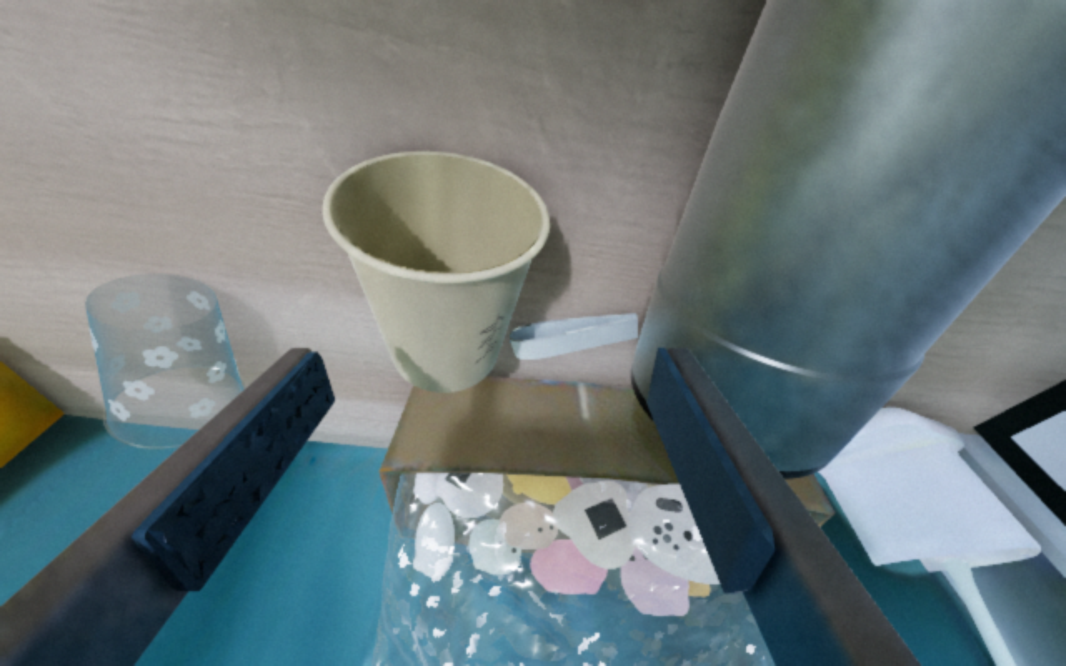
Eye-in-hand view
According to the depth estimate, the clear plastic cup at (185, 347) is 6.8 inches from the camera.
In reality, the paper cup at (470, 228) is 2.7 inches wide.
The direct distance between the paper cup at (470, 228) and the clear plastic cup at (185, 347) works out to 5.9 inches.
